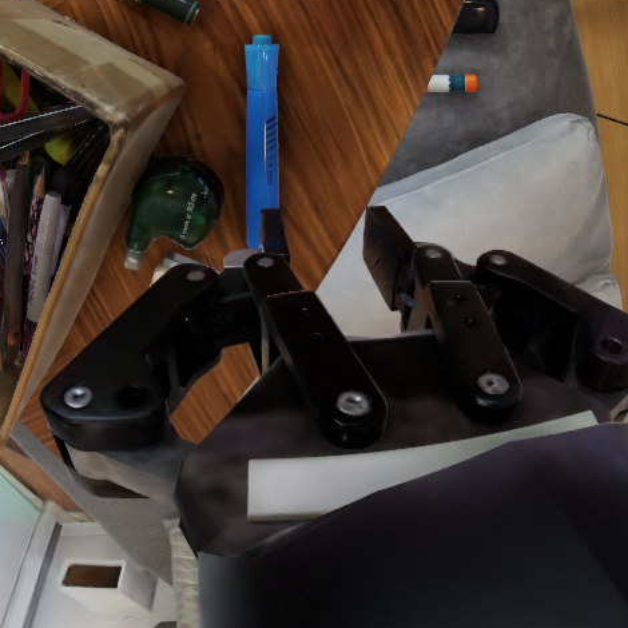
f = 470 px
which one is more distant the surface at (282,384) or the blue marker seen at (263,155)
Answer:
the blue marker seen at (263,155)
Between the surface at (131,189) and the surface at (267,354), what's closest to the camera?
Answer:
the surface at (267,354)
How far are the surface at (507,278) and the blue marker seen at (263,155) from each other?
Answer:
15.8 cm
